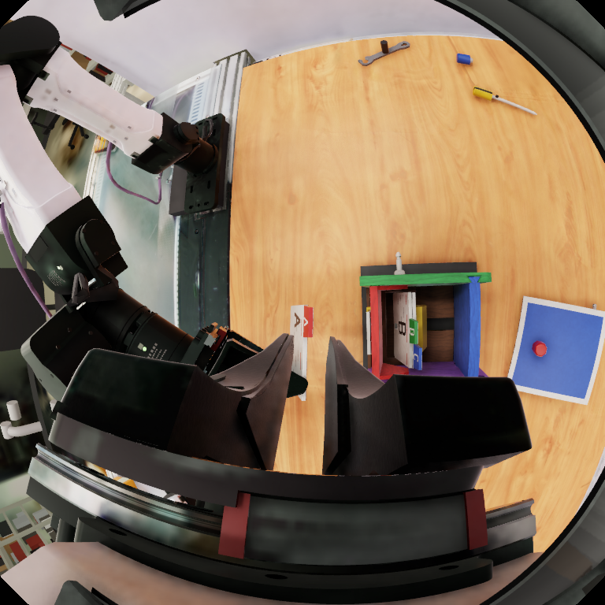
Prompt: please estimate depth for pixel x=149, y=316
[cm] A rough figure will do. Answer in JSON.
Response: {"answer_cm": 23}

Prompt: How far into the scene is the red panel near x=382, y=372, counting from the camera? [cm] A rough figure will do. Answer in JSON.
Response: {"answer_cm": 30}

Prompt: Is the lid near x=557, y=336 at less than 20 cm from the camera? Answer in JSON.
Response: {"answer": false}

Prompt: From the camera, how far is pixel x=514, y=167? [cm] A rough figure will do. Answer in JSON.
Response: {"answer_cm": 30}

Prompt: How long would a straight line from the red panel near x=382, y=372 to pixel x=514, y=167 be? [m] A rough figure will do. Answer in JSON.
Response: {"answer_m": 0.36}

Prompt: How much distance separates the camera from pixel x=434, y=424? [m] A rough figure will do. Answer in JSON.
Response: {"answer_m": 0.03}

